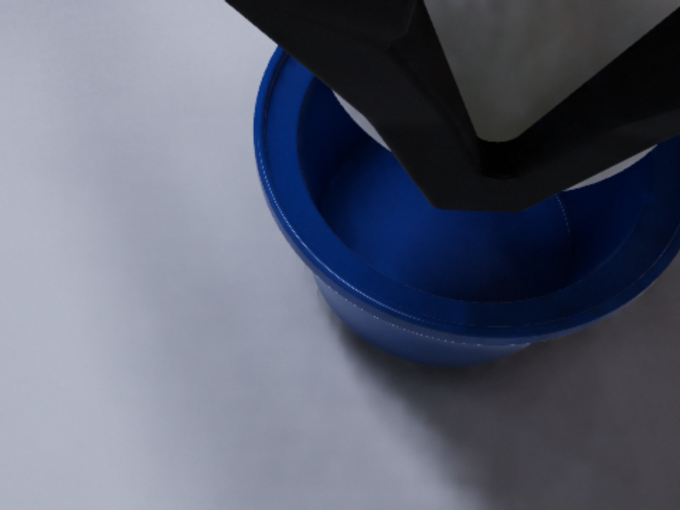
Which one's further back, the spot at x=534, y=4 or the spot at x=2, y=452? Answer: The spot at x=2, y=452
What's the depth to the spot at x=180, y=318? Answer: 188 millimetres
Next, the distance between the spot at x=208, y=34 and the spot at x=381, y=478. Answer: 120 millimetres
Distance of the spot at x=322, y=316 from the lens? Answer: 190 millimetres
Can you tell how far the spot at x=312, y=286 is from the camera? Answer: 193 millimetres
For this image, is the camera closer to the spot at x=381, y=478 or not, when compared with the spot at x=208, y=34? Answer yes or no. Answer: Yes
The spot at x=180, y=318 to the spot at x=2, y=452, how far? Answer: 45 millimetres
